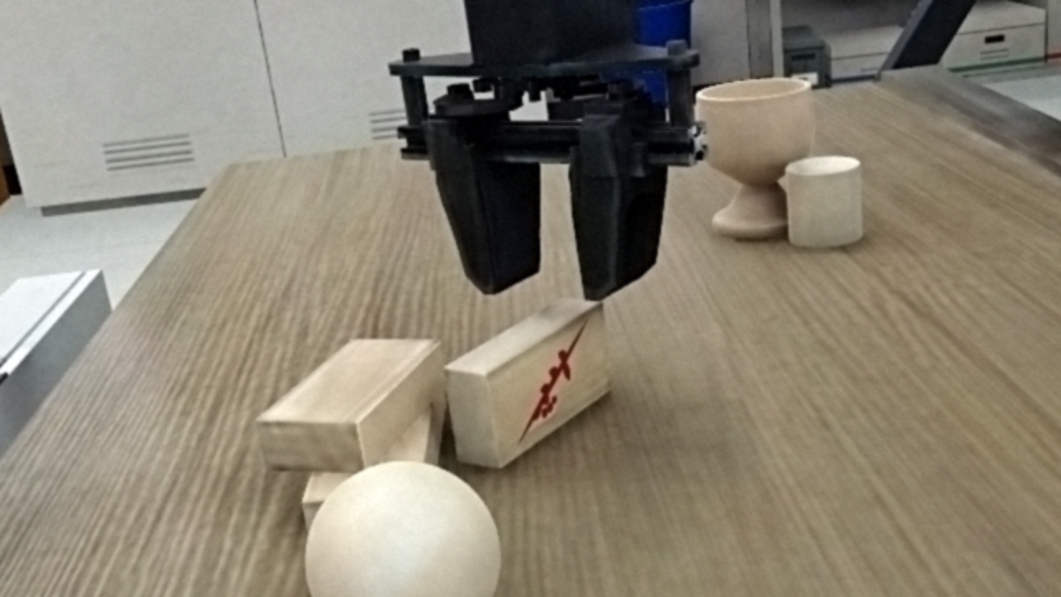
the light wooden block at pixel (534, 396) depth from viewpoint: 38.6 cm.
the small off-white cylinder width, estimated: 2.9 cm.
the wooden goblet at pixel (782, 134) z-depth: 54.0 cm.
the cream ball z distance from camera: 27.1 cm.
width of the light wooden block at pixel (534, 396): 3.2 cm.
